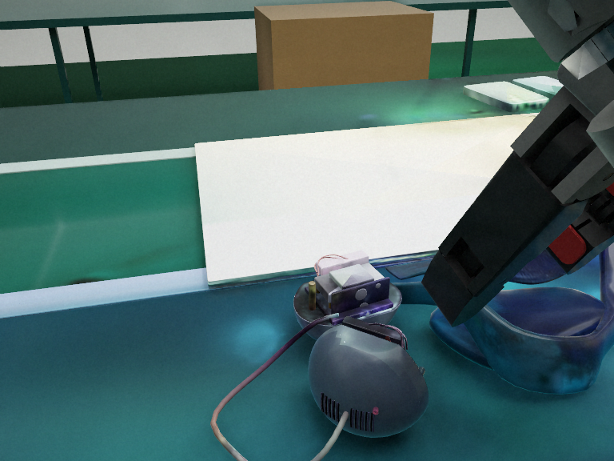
Q1. how far away is the white box at x=496, y=91 from the grey cover at x=340, y=380
A) 20 in
B) 10 in
C) 42 in
D) 5 in
A1. C)

Q2. Less than 6.6 in from the camera: is that where the spot at x=454, y=322 is?
A) No
B) Yes
A2. A)

Q3. Estimate, in the real 3D scene, the distance from the spot at x=129, y=202 to the spot at x=337, y=284.
A) 17 in
B) 34 in
C) 66 in
A3. A)

Q4. What's the camera depth reading for the white box at x=496, y=91?
A) 83 in
B) 50 in
C) 18 in
D) 30 in
A4. B)

